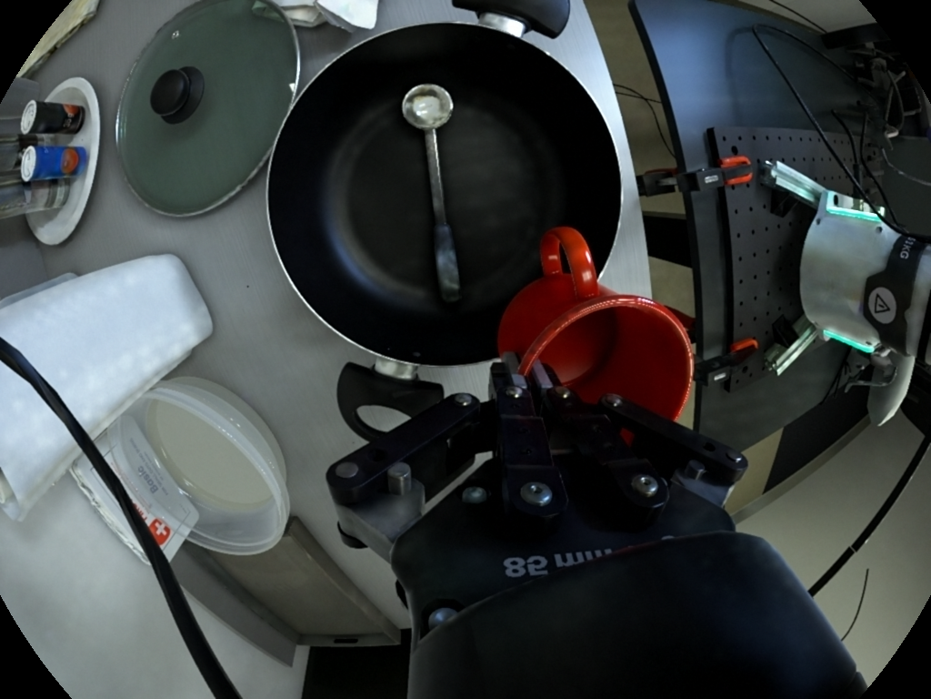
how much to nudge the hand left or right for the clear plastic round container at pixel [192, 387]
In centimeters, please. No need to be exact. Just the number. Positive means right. -32
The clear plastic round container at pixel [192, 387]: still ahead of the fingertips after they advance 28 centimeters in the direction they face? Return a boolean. False
